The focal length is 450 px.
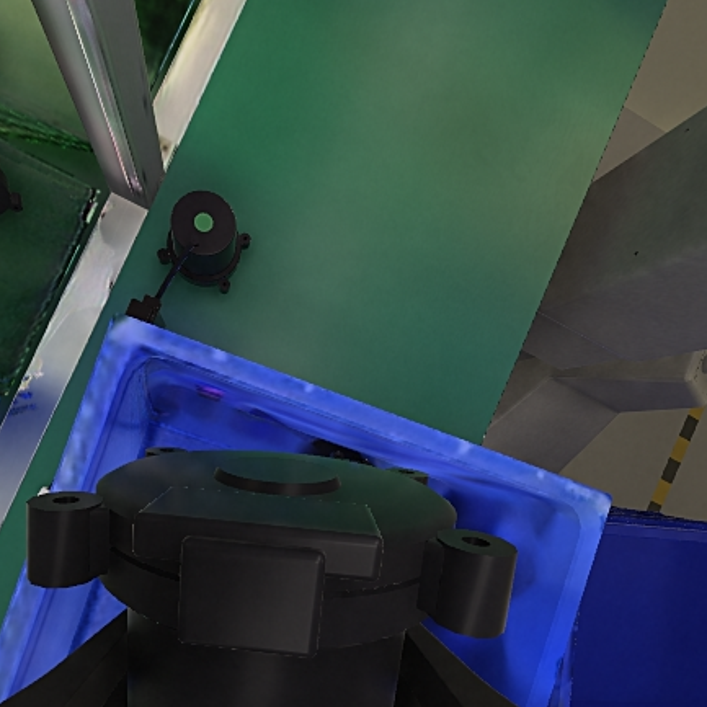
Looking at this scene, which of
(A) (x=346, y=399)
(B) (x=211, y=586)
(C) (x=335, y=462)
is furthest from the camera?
(A) (x=346, y=399)

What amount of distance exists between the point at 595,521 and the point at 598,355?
0.410 metres

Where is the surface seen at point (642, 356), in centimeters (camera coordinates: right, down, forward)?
(34.5, 2.4, 63.9)

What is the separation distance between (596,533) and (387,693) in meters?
0.313

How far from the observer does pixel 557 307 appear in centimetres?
60.8

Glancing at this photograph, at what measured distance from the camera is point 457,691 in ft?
0.208

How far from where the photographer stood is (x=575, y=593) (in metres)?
0.316

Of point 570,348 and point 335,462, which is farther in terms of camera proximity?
point 570,348

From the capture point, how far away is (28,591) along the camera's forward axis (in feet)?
0.676

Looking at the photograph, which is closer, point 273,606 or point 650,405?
point 273,606

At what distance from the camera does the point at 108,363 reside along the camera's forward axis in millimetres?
248

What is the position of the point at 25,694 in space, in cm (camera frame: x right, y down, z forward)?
(-4.9, 5.1, 5.0)

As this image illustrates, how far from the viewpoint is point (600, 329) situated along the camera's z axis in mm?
616

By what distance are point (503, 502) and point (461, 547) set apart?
1.228 feet

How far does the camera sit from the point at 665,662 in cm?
81.7

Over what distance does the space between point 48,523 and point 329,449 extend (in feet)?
1.298

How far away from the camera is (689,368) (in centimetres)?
76.4
